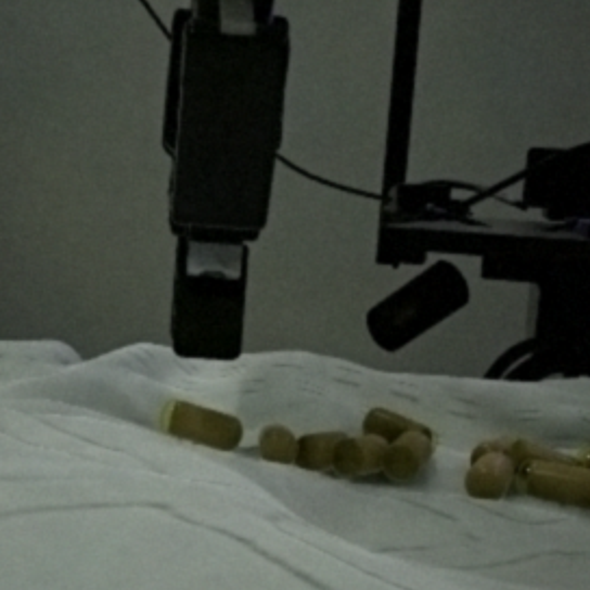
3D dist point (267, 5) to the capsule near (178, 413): 131 millimetres
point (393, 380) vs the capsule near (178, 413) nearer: the capsule near (178, 413)
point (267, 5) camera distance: 311 millimetres
